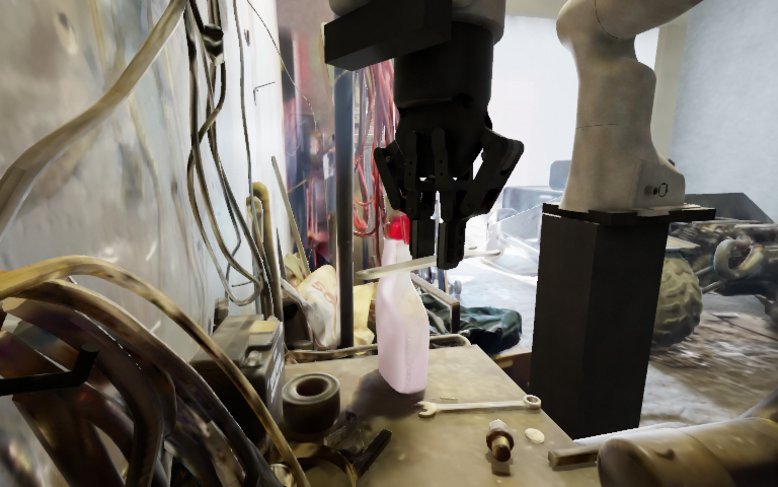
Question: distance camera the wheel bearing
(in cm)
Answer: 38.2

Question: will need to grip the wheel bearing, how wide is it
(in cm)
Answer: 6.1

